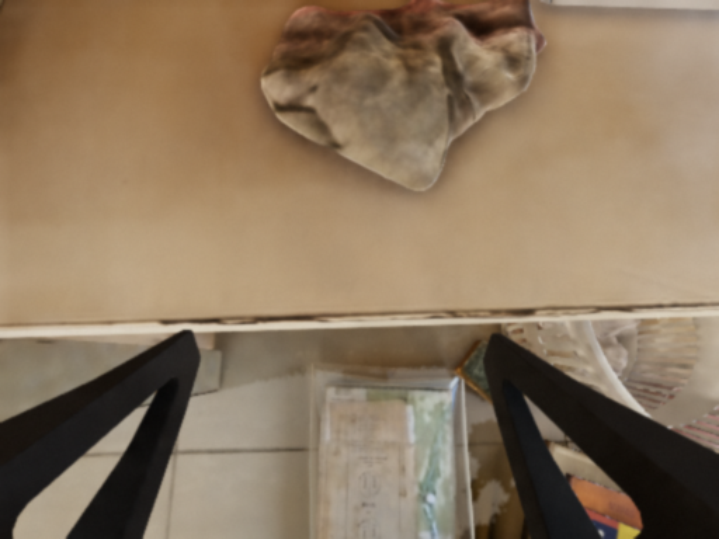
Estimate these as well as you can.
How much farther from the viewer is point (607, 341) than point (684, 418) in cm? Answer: 12.4 cm
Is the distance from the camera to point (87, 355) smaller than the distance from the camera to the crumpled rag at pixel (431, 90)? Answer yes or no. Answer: no
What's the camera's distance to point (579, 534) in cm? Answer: 8.3 cm
